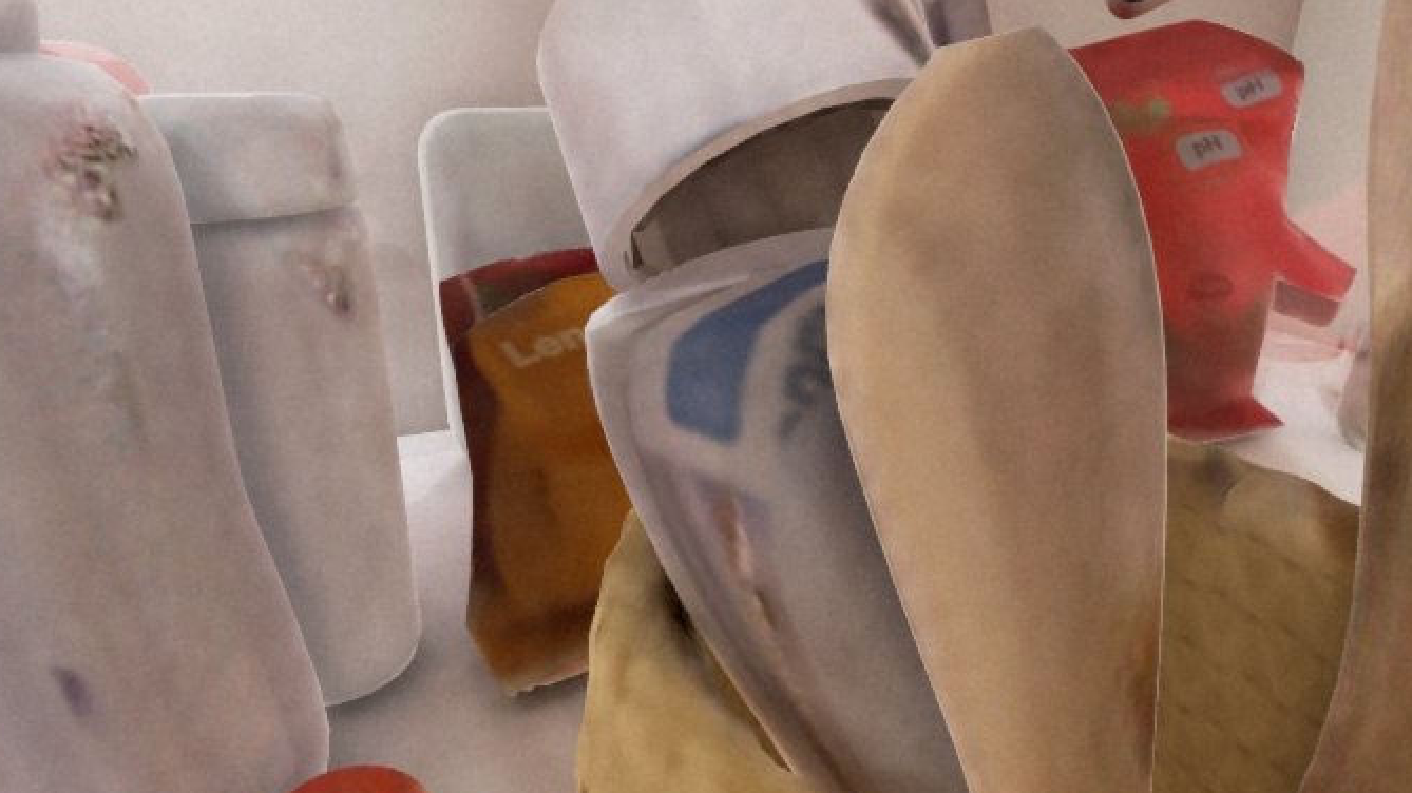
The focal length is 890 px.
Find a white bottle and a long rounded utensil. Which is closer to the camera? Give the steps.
White bottle: pixel (77, 462), depth ≈ 12.5 cm
Long rounded utensil: pixel (1009, 205), depth ≈ 5.4 cm
Compare the depths: 5.4 < 12.5
Closer: long rounded utensil
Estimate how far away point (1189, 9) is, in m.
0.46
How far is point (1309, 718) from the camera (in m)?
0.12
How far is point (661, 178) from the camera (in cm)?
7.9
